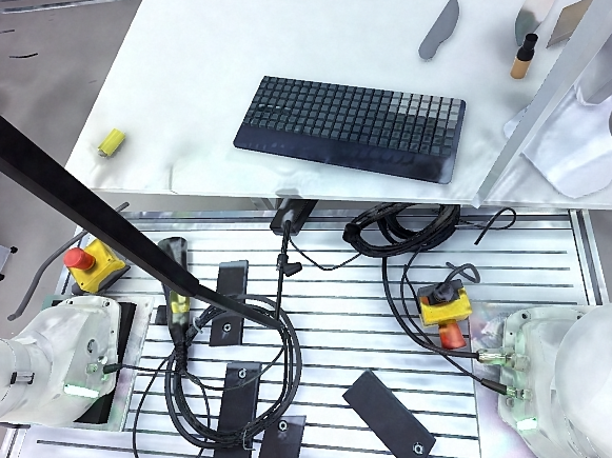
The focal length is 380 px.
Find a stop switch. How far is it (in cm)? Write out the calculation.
Pixel: (92, 262)
Edges: (73, 248), (109, 287)
Size in the image = sqrt((109 - 73)^2 + (287 - 248)^2) = 53 px
Actual size: about 10.7 cm
Distance = focal length * actual size / size in the image = 380 * 10.7 / 53 = 76.7 cm
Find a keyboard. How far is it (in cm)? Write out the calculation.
Pixel: (386, 138)
Edges: (249, 106), (457, 143)
Size in the image = sqrt((457 - 249)^2 + (143 - 106)^2) = 211 px
Actual size: about 42.1 cm
Distance = focal length * actual size / size in the image = 380 * 42.1 / 211 = 75.8 cm
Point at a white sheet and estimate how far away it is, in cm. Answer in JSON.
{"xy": [570, 124], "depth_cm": 67.5}
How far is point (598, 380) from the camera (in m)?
0.250
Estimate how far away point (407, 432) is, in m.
0.584
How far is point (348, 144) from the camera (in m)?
0.725
